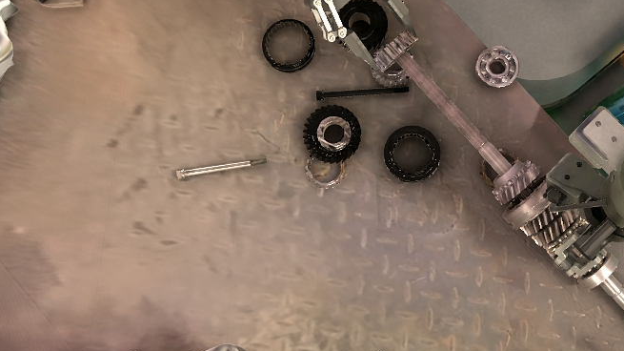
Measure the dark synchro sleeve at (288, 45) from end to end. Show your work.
Physical size ~ 6.6 cm
Edge pixels: (277, 21), (300, 69)
Size in the image = sqrt((300 - 277)**2 + (69 - 21)**2) = 53 px
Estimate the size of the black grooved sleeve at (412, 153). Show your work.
Physical size ~ 7.0 cm
Edge pixels: (412, 124), (412, 183)
Size in the image = 183 - 124 = 59 px
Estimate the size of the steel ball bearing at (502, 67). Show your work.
Physical size ~ 5.3 cm
Edge pixels: (475, 67), (519, 67)
Size in the image = 519 - 475 = 44 px
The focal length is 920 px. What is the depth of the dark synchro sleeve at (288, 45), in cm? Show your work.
Depth = focal length * physical size / size in the image = 920 * 6.6 / 53 = 114.6 cm
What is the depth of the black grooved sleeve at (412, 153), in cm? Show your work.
Depth = focal length * physical size / size in the image = 920 * 7.0 / 59 = 109.2 cm
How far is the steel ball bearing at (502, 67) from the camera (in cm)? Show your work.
Depth = focal length * physical size / size in the image = 920 * 5.3 / 44 = 110.8 cm
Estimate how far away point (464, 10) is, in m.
1.646
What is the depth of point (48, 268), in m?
1.118
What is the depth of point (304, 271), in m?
1.092
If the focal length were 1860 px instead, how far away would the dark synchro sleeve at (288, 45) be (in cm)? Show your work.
Depth = focal length * physical size / size in the image = 1860 * 6.6 / 53 = 231.6 cm
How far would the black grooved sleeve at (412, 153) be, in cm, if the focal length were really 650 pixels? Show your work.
Depth = focal length * physical size / size in the image = 650 * 7.0 / 59 = 77.1 cm
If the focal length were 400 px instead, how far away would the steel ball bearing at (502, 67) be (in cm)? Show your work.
Depth = focal length * physical size / size in the image = 400 * 5.3 / 44 = 48.2 cm
